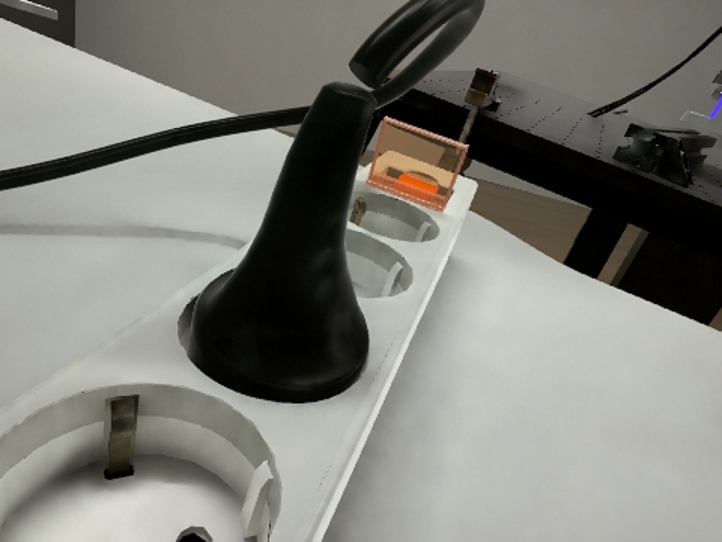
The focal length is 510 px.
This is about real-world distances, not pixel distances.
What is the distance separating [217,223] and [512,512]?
0.161m

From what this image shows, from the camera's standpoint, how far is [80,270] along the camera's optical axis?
0.560 ft

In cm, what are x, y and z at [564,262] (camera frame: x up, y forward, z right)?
(2.1, 125.3, 50.2)

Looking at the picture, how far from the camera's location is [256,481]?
80 millimetres

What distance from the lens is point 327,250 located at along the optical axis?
90 millimetres

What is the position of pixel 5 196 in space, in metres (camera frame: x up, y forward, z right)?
(0.028, 0.197, -0.136)

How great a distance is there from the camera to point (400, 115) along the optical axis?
1.529ft

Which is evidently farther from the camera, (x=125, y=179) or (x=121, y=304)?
(x=125, y=179)

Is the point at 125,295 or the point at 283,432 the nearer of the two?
the point at 283,432

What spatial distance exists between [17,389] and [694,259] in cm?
50.7

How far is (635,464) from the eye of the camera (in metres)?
0.161

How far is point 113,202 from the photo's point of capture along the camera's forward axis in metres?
0.216

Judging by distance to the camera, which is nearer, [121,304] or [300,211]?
[300,211]

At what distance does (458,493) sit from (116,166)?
0.212 meters

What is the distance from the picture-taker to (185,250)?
19.9 centimetres

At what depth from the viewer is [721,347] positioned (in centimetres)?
25.7

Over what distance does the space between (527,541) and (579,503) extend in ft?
0.082
